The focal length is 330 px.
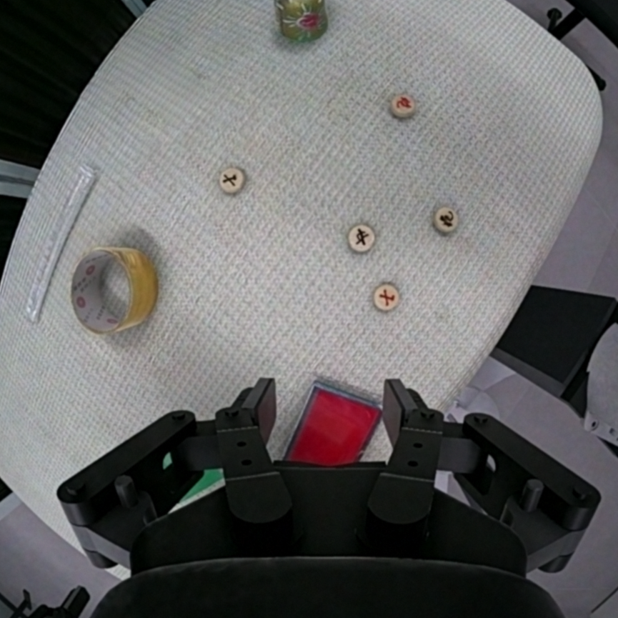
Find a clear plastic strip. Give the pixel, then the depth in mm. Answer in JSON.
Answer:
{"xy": [61, 232], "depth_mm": 326}

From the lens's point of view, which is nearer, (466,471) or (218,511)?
(218,511)

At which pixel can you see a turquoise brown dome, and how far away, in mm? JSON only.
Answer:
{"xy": [294, 23], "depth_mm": 261}

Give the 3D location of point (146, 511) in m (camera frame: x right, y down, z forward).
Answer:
(-0.042, 0.051, 0.067)

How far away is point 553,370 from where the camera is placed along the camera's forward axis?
0.358m

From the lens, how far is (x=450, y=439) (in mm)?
98

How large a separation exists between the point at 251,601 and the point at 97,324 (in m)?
0.365

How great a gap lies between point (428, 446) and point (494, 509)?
35 mm

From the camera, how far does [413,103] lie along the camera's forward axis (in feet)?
0.943

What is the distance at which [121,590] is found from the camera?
24mm

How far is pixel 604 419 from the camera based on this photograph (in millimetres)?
275

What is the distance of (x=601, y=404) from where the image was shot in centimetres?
28.2

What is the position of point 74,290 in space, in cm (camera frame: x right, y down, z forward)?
(-25.0, -2.2, 29.6)

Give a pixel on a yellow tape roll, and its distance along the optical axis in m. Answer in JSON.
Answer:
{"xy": [90, 287], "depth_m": 0.323}

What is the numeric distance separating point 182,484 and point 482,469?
104mm

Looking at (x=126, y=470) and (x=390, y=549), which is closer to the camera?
(x=390, y=549)

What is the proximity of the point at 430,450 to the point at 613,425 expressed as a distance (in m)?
0.388

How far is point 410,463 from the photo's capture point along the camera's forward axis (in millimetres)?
72

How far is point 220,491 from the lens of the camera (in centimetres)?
6.9

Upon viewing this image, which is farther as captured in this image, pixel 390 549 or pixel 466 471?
pixel 466 471
